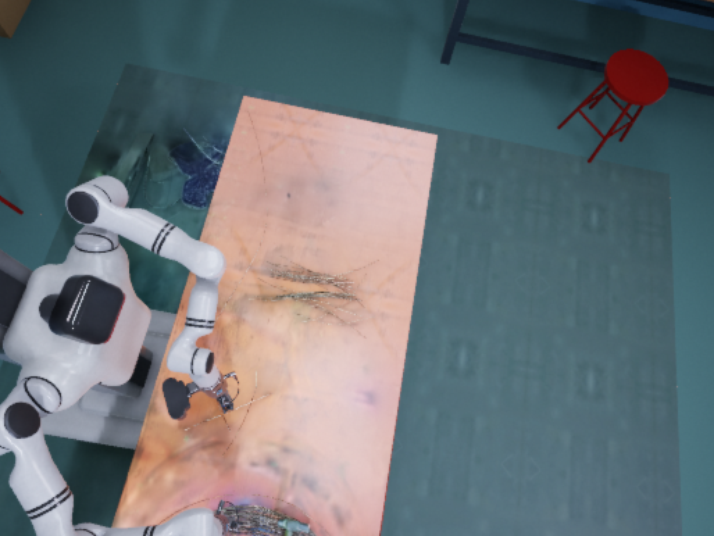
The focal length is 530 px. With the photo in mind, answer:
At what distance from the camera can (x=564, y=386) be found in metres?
2.33

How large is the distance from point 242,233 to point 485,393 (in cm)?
129.3

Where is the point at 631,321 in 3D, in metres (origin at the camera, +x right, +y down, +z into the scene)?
(1.313, 0.256, 2.454)

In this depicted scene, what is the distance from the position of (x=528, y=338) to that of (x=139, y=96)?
2233mm

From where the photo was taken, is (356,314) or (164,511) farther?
(356,314)

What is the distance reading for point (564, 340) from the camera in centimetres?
240.0

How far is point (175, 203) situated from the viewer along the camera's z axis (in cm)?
252.2

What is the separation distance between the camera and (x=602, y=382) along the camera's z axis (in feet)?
7.68

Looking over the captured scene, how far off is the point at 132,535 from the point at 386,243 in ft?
3.44

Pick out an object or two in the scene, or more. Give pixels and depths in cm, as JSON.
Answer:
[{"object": "hammer", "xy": [291, 525], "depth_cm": 136.5}, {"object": "dark blue rag", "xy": [193, 165], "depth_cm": 257.9}]

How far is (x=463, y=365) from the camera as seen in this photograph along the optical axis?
233.2 centimetres

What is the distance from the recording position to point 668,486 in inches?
86.54

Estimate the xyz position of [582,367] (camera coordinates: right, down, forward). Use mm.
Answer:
(1036, 456, 2361)

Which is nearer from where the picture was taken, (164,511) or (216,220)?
(164,511)

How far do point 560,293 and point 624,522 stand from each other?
1018 mm

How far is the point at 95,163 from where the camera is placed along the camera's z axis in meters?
2.57

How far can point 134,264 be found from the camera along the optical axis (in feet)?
7.89

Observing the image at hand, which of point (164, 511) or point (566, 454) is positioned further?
point (566, 454)
